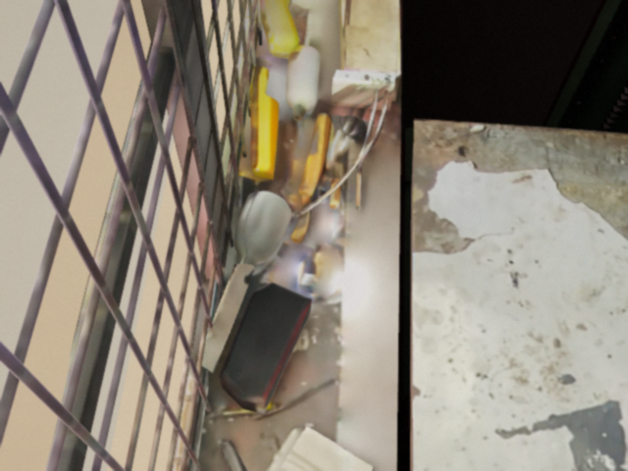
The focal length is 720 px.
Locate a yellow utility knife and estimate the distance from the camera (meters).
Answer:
[263, 116], 0.713 meters

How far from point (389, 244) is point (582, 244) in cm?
16.9

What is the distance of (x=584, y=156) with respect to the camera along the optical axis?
646 millimetres

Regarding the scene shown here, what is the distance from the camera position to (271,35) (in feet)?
2.450

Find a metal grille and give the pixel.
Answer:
[49, 188]

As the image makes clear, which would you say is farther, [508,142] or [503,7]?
[503,7]

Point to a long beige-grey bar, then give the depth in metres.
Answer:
[239,278], 0.598 metres

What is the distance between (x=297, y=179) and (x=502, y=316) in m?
0.246

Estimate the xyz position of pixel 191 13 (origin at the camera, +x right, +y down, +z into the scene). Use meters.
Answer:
(-0.071, -0.129, 0.418)

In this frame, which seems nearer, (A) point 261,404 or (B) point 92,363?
(B) point 92,363

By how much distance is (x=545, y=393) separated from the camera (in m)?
0.537

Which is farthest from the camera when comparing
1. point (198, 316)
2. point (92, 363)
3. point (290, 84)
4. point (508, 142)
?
point (290, 84)

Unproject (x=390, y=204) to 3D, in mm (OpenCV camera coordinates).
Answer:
(73, -30, 693)

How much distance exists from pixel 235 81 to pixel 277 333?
0.713 feet

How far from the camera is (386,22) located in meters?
0.754

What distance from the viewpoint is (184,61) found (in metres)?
0.405

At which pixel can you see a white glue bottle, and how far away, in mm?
[304,62], 735 mm

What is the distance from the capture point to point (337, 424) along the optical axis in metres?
0.587

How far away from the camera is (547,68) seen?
1718mm

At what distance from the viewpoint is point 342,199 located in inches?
27.35

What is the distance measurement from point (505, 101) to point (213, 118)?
1289mm
